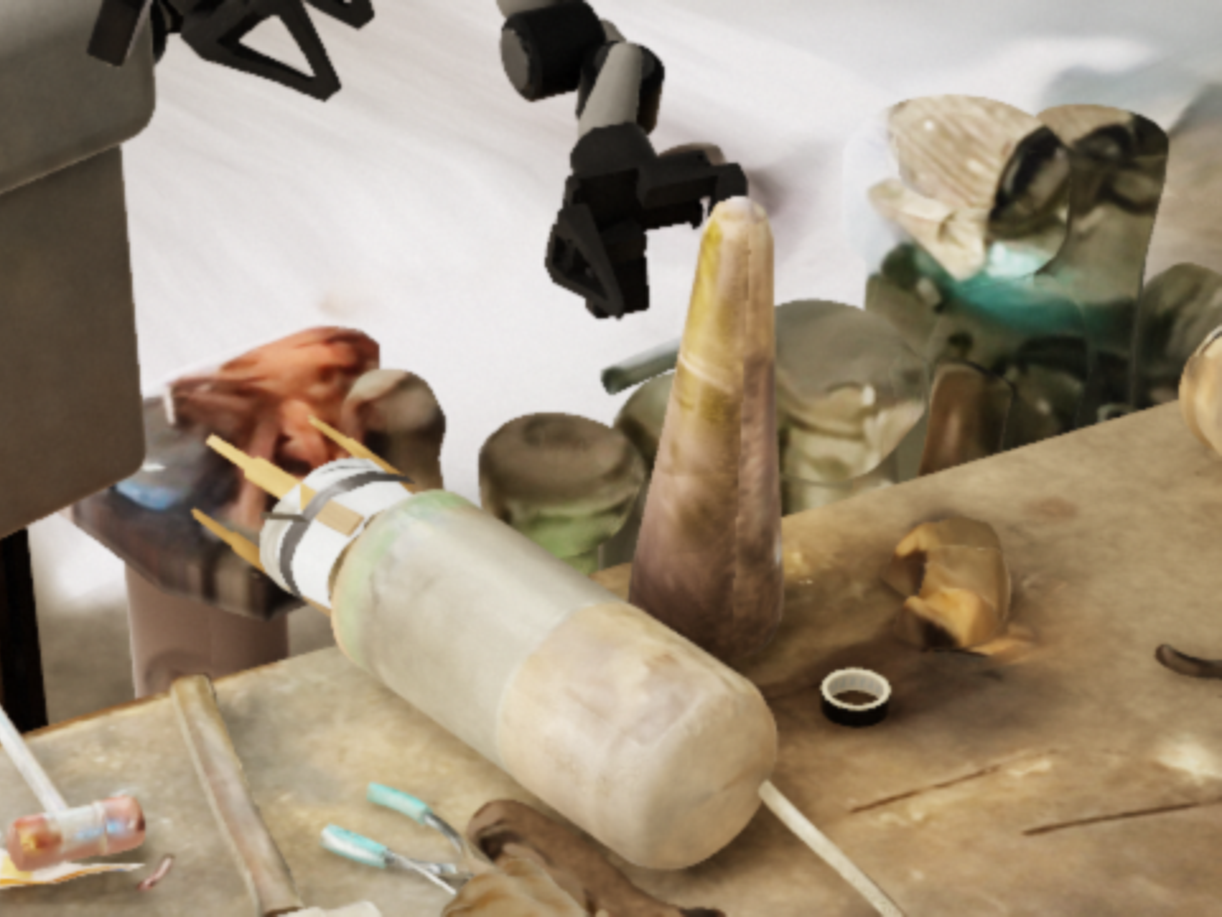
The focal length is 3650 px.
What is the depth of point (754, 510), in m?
2.410
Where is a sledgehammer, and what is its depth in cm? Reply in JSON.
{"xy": [215, 747], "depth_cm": 235.9}
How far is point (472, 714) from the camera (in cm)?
231.2
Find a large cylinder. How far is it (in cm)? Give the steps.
Location: (484, 599)
Edges: (346, 542), (753, 814)
Span in pixels = sqrt((753 - 346)^2 + (814 - 542)^2) = 490 px
True span ≈ 32.9 cm
Depth = focal length * true span / span in pixels = 3650 * 32.9 / 490 = 245.1 cm
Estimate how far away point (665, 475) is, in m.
2.414
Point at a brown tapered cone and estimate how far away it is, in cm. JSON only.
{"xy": [716, 564], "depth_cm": 241.9}
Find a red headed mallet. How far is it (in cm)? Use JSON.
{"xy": [54, 826], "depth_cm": 227.2}
